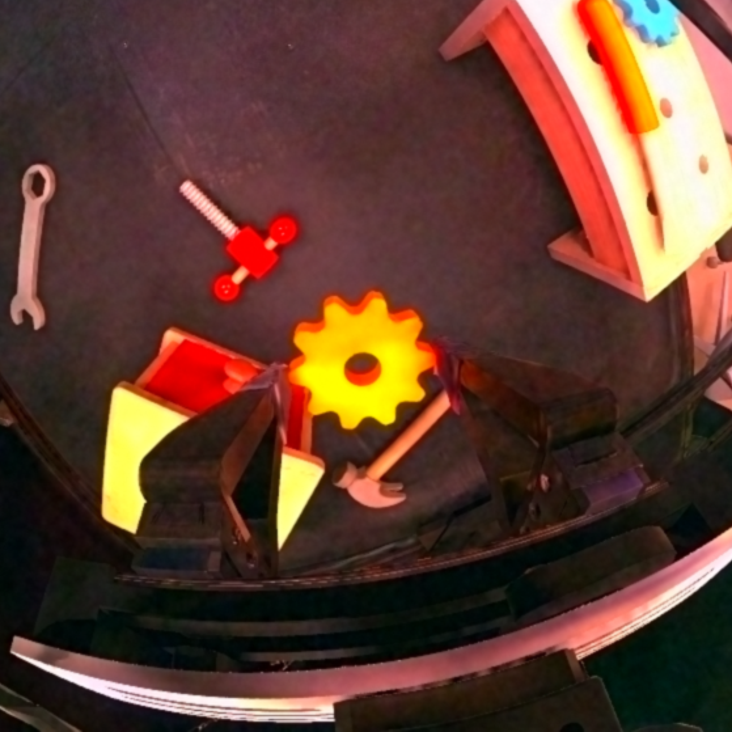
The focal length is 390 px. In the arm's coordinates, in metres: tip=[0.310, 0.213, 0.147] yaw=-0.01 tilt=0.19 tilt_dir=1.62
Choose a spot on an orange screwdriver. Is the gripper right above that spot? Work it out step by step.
Orange screwdriver: pixel (600, 22)
Spot straight below the gripper: (343, 266)
Gap right in the picture ~ 0.140 m
Gap up in the picture ~ 0.148 m
Picture right, in the arm's axes = (cos(yaw), sin(yaw)) = (cos(-0.01), sin(-0.01)) = (1.000, -0.010)
Picture up, in the arm's axes = (-sin(yaw), cos(yaw)) = (0.010, 1.000)
Move = gap right * picture right + gap up * picture up = 0.140 * (1.000, -0.010) + 0.148 * (0.010, 1.000) = (0.141, 0.147) m
New position = tip + move = (0.310, 0.213) + (0.141, 0.147) = (0.451, 0.360) m
Distance to move = sqrt(0.141**2 + 0.147**2) = 0.204 m
Lined up (within 0.02 m)? 0.204 >= 0.02, so no
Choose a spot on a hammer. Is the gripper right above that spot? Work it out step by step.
Hammer: pixel (368, 479)
Spot straight below the gripper: (343, 266)
Gap right in the picture ~ 0.000 m
Gap up in the picture ~ -0.202 m
Picture right, in the arm's axes = (cos(yaw), sin(yaw)) = (cos(-0.01), sin(-0.01)) = (1.000, -0.010)
Picture up, in the arm's axes = (-sin(yaw), cos(yaw)) = (0.010, 1.000)
Move = gap right * picture right + gap up * picture up = 0.000 * (1.000, -0.010) + (-0.202) * (0.010, 1.000) = (-0.002, -0.202) m
New position = tip + move = (0.310, 0.213) + (-0.002, -0.202) = (0.308, 0.011) m
Distance to move = sqrt((-0.002)**2 + (-0.202)**2) = 0.202 m
Lined up (within 0.02 m)? 0.202 >= 0.02, so no
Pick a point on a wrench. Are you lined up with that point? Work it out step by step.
Wrench: pixel (32, 256)
Spot straight below the gripper: (343, 266)
Gap right in the picture ~ -0.289 m
Gap up in the picture ~ 0.056 m
Picture right, in the arm's axes = (cos(yaw), sin(yaw)) = (cos(-0.01), sin(-0.01)) = (1.000, -0.010)
Picture up, in the arm's axes = (-sin(yaw), cos(yaw)) = (0.010, 1.000)
Move = gap right * picture right + gap up * picture up = -0.289 * (1.000, -0.010) + 0.056 * (0.010, 1.000) = (-0.288, 0.059) m
New position = tip + move = (0.310, 0.213) + (-0.288, 0.059) = (0.022, 0.272) m
Distance to move = sqrt((-0.288)**2 + 0.059**2) = 0.294 m
Lined up (within 0.02 m)? 0.294 >= 0.02, so no
